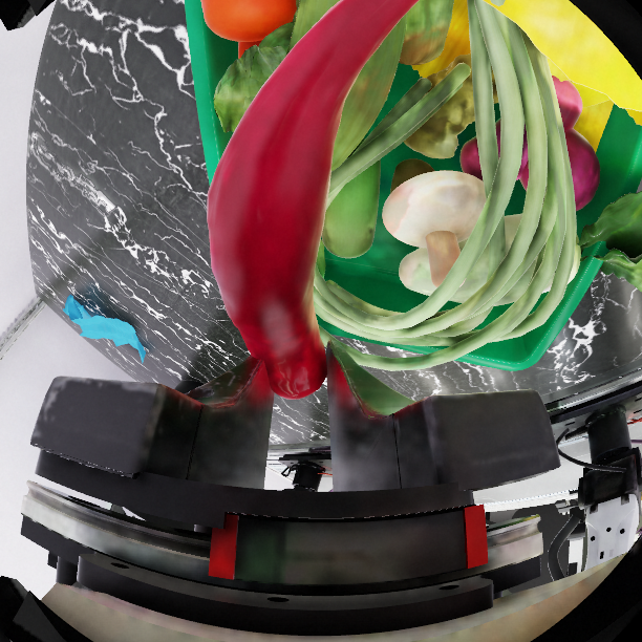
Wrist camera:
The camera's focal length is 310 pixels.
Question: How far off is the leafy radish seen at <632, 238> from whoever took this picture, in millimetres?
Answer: 104 millimetres from the camera.

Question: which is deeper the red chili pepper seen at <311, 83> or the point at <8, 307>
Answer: The point at <8, 307>, by depth.

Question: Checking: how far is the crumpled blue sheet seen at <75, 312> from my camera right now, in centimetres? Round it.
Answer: 46 centimetres, roughly.

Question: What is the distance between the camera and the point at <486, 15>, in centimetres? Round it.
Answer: Roughly 6 centimetres.

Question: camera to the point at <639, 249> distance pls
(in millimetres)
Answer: Around 103 millimetres.

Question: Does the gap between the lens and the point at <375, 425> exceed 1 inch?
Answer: Yes

